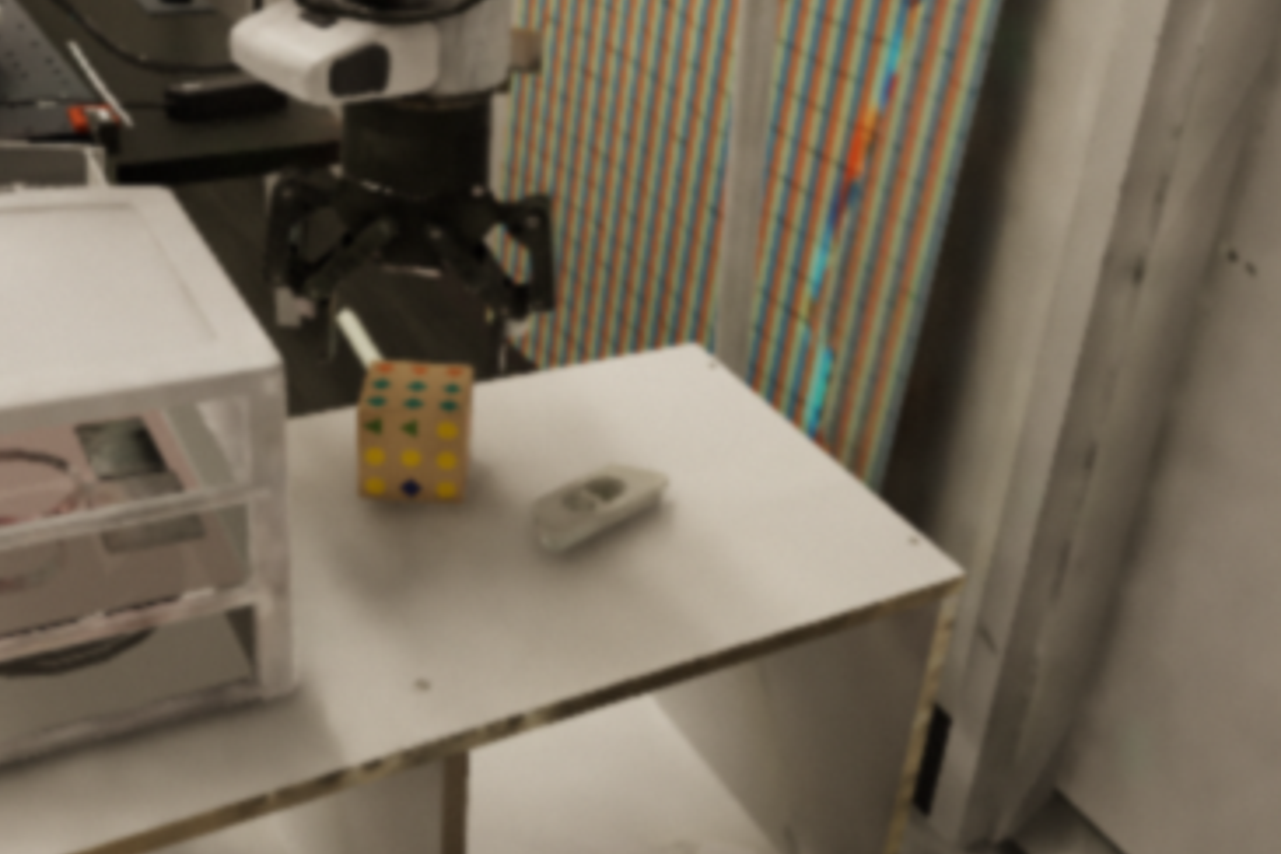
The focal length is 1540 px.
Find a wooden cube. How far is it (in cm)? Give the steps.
Pixel: (404, 397)
Edge pixels: (414, 364), (414, 500)
Size in the image = 500 - 364 = 136 px
Actual size ~ 7.7 cm
Depth = focal length * actual size / size in the image = 1540 * 7.7 / 136 = 87.2 cm
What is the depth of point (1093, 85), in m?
1.43
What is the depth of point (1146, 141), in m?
1.40
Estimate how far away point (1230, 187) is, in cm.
147.7
